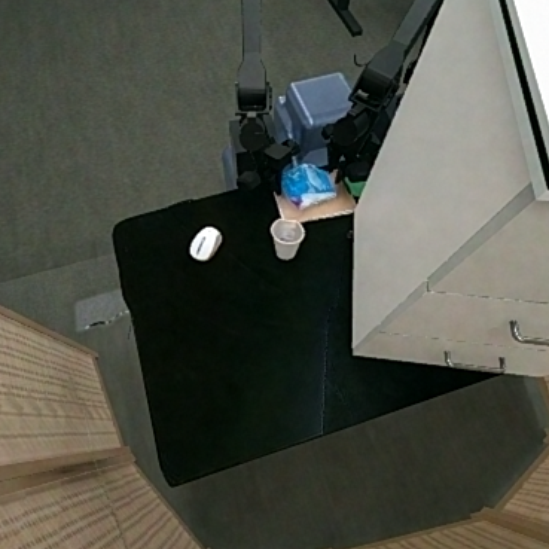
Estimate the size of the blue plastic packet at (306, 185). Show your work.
True size ≈ 12.6 cm
Edge pixels: (287, 194), (328, 176)
Size in the image = √((328 − 287)² + (194 − 176)²) = 45 px
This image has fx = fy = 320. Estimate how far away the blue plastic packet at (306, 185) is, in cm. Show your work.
Depth = focal length × true size / size in the image = 320 × 12.6 / 45 = 89.6 cm
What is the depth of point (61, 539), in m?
0.664
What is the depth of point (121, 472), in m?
1.146
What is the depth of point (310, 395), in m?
0.707
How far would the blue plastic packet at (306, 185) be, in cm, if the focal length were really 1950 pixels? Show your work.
Depth = focal length × true size / size in the image = 1950 × 12.6 / 45 = 546.0 cm
